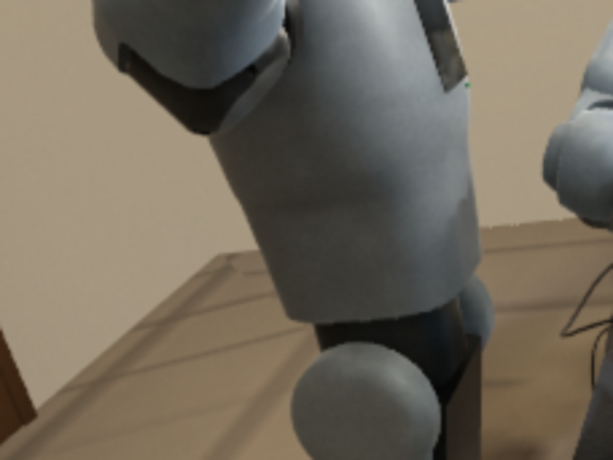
Work out how far pixel <563, 168> is from the camera's viewpoint. Report lengths in centimeters. No need to be exact. Tell me briefly.
In this image, the depth of pixel <563, 168> is roughly 84cm.
Work out how far pixel <474, 367> is from the camera's viewpoint. Report lengths in centimeters. No need to be exact. Tell me briefly.
In this image, the depth of pixel <474, 367> is roughly 105cm.
Work out how far pixel <168, 63> is from the camera's viewpoint. Report lengths in centimeters. No need to be exact. Tell me briefly.
In this image, the depth of pixel <168, 63> is roughly 68cm.
Work out how far pixel <176, 79> is from the camera's viewpoint. Report lengths in centimeters. No need to be exact. Tell me briefly.
In this image, the depth of pixel <176, 79> is roughly 69cm.
Judging from the image, how far is pixel <168, 63> from pixel <563, 168>? Report lengths in centimeters. No need to be exact. Tell me briefly.
The distance from pixel <168, 63> to pixel <563, 168> is 35cm.
Quick check: how far is pixel <474, 367> from pixel <176, 79>? Report lengths in centimeters. No need to be exact. Tell me briefly.
distance from pixel <474, 367> to pixel <176, 79> is roughly 50cm
